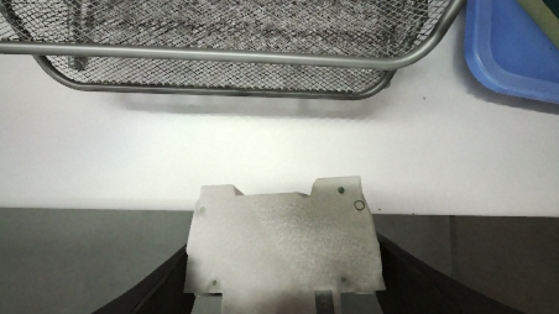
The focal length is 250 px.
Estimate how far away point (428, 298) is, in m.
0.07
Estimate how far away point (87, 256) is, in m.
0.90
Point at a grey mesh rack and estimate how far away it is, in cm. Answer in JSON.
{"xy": [68, 48], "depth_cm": 12.1}
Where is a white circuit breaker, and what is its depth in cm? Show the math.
Pixel: (309, 276)
Edge pixels: (188, 255), (378, 242)
Apparent size = sqrt((378 - 188)^2 + (255 - 242)^2) = 190 px
True size: about 7.5 cm
Depth = focal length * true size / apparent size = 250 * 7.5 / 190 = 9.9 cm
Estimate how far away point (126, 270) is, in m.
0.90
